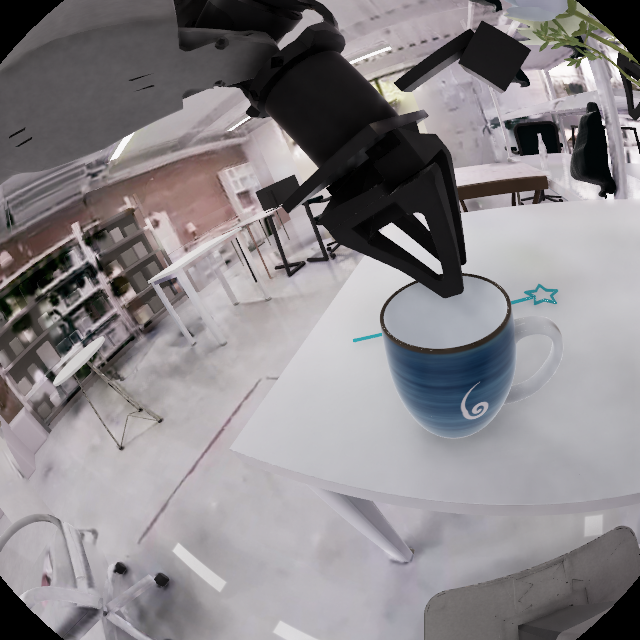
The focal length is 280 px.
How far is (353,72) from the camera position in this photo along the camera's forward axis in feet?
0.346

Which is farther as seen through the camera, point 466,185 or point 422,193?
point 466,185

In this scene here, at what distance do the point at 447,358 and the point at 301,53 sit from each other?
16.5 cm

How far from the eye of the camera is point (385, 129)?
0.093 m

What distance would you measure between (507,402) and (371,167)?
0.179m

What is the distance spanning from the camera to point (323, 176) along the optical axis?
11.3cm

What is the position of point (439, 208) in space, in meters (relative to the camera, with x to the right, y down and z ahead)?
(0.053, -0.050, 0.111)

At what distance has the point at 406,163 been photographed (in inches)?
4.20

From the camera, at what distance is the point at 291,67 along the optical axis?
0.102 m

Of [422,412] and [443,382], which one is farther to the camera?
[422,412]

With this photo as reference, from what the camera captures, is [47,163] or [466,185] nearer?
[47,163]

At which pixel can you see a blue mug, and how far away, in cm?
[428, 357], 12.5 cm

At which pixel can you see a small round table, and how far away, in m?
[80,362], 1.227 m

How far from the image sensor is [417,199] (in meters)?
0.111

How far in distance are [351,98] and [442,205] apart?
0.069m

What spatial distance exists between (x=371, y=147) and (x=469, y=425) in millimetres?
160

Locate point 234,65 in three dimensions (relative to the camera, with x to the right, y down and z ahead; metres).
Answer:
(-0.046, -0.138, 0.104)

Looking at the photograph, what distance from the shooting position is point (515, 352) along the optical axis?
130 millimetres

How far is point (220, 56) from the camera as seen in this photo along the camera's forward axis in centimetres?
9.4

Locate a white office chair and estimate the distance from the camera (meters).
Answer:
(162, 581), 0.635 meters
